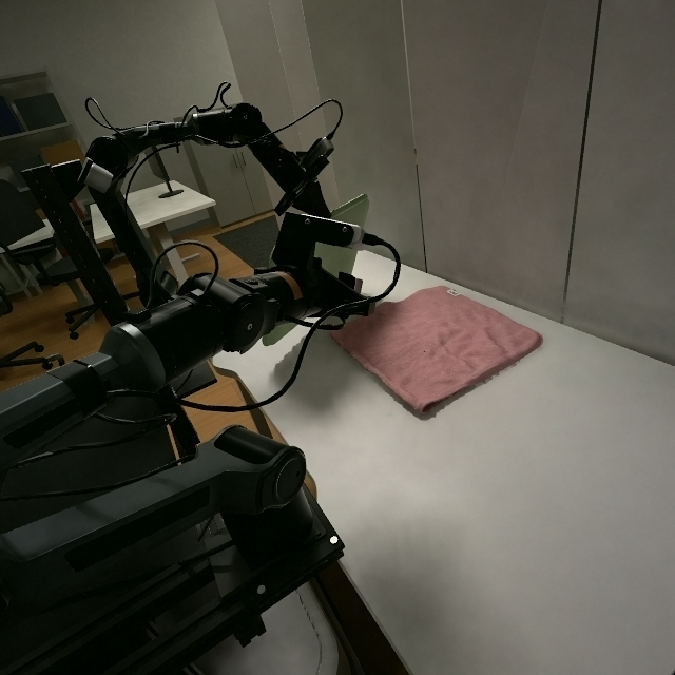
Farther one, the point at 107,366 or the point at 513,319? -> the point at 513,319
Depth reading at the point at 527,493 in m? -> 0.54 m
If I drew a straight line from the pink towel at 459,353 to the point at 458,284, how long would it be in m? -> 0.33 m
